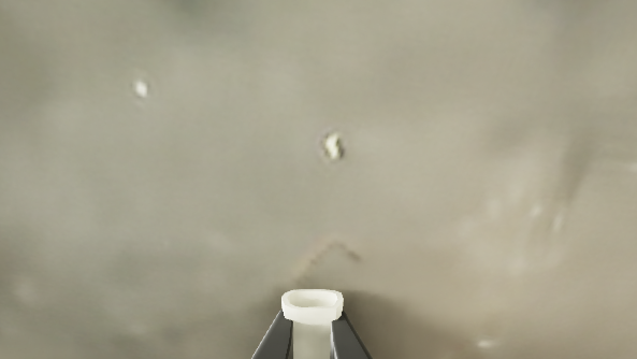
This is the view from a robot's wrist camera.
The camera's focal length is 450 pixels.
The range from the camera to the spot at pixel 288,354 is 8.3 centimeters.
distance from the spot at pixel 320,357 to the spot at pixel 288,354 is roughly 2.2 centimeters
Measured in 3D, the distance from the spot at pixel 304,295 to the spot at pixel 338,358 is 2.2 centimeters.
